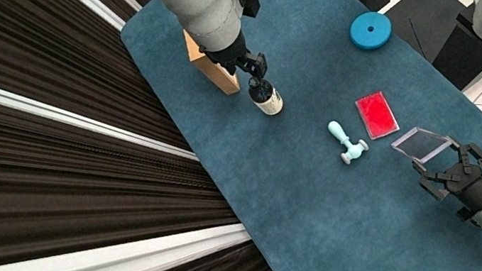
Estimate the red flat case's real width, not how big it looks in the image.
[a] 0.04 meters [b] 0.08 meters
b
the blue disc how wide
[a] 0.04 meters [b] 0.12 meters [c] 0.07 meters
b
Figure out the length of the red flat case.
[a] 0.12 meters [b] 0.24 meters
a
